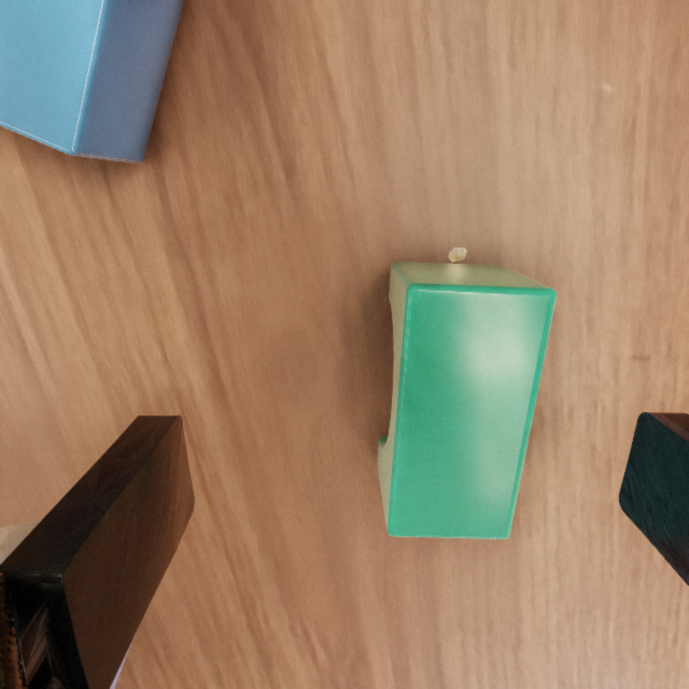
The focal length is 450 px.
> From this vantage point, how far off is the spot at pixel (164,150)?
10.5 cm
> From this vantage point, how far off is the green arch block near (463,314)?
8.7 cm
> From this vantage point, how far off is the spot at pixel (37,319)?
11.8 cm
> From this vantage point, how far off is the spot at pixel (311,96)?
10.1 cm
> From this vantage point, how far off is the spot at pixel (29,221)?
11.0 cm
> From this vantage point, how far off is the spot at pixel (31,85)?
7.4 cm
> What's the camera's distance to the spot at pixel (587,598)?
15.0 cm
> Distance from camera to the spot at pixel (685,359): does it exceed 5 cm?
yes
